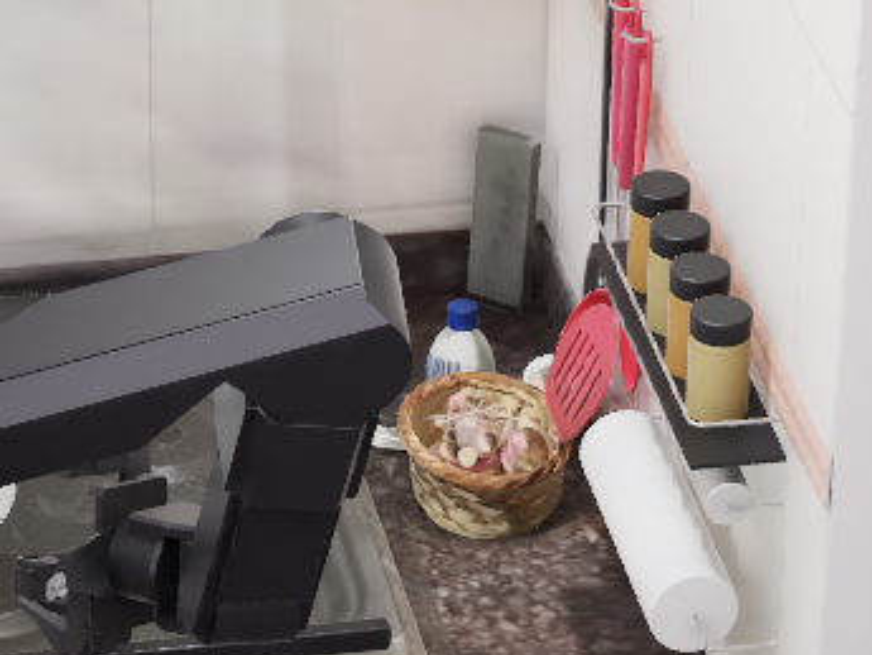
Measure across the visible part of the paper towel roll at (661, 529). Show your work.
Physical size ≈ 6.3 cm
Opposite edges: (617, 548), (700, 513)
Size in pixels = √((700 − 617)² + (548 − 513)²) = 90 px
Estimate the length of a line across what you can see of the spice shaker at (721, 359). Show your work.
Physical size ≈ 4.2 cm
Opposite edges: (687, 358), (750, 360)
Size in pixels = √((750 − 687)² + (360 − 358)²) = 63 px
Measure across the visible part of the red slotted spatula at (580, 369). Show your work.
Physical size ≈ 10.7 cm
Opposite edges: (558, 437), (603, 303)
Size in pixels = √((603 − 558)² + (437 − 303)²) = 141 px
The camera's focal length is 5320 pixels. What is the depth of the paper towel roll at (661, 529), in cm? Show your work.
Distance from the camera = focal length × physical size / size in pixels = 5320 × 6.3 / 90 = 372.4 cm
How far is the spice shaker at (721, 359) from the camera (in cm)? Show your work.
Distance from the camera = focal length × physical size / size in pixels = 5320 × 4.2 / 63 = 354.7 cm
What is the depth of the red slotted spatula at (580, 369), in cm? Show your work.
Distance from the camera = focal length × physical size / size in pixels = 5320 × 10.7 / 141 = 403.7 cm
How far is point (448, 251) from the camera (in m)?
4.353
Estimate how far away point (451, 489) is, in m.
4.011
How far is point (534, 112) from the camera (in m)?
4.313
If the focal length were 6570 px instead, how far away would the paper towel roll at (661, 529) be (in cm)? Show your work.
Distance from the camera = focal length × physical size / size in pixels = 6570 × 6.3 / 90 = 459.9 cm
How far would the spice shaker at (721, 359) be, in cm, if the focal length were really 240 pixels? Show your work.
Distance from the camera = focal length × physical size / size in pixels = 240 × 4.2 / 63 = 16.0 cm
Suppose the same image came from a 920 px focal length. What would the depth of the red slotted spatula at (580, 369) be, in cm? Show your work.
Distance from the camera = focal length × physical size / size in pixels = 920 × 10.7 / 141 = 69.8 cm
